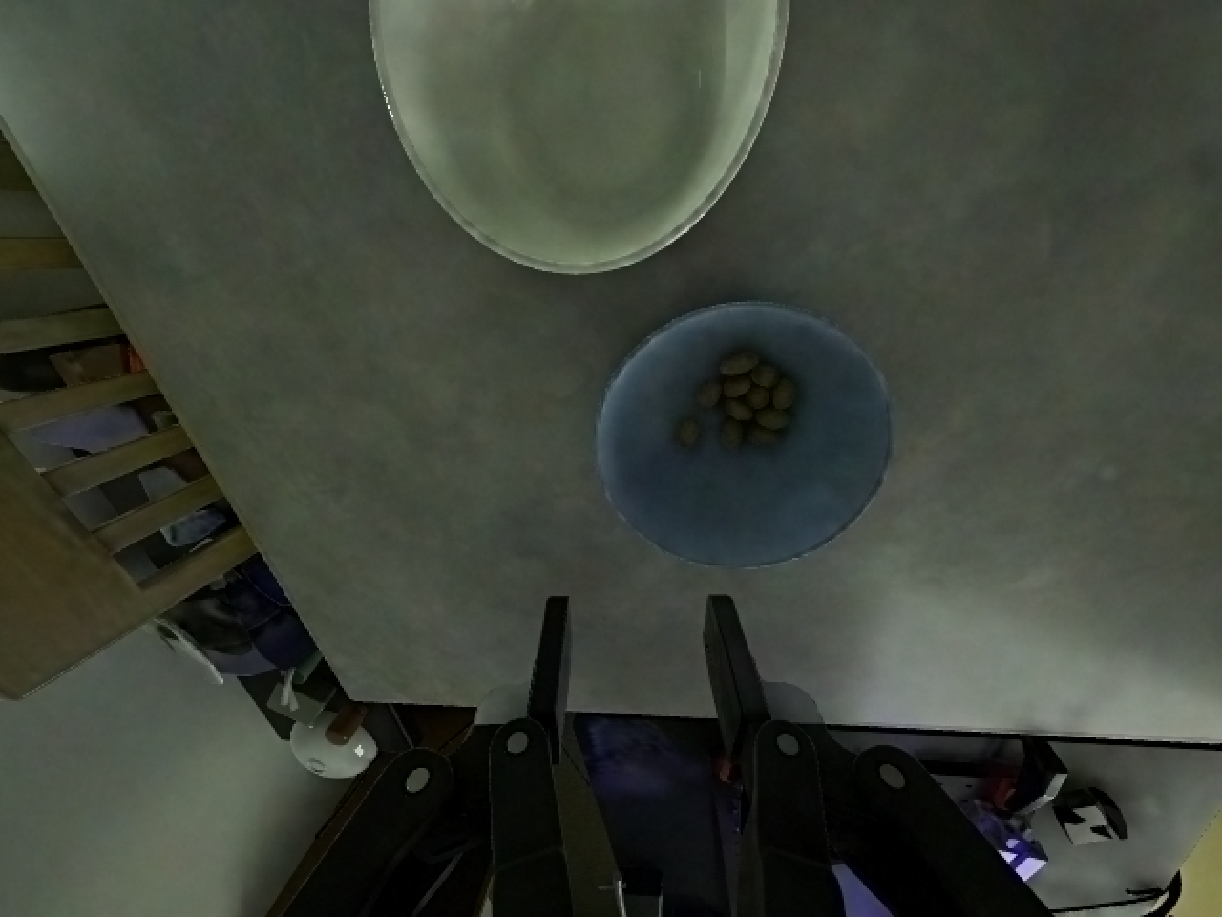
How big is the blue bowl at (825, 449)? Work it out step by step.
Real size ≈ 15.1 cm
Edges: (594, 435), (895, 435)
Size in the image = 895 − 594 = 301 px
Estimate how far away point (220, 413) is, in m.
0.366
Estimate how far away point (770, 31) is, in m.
0.155
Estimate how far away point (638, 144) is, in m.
0.230
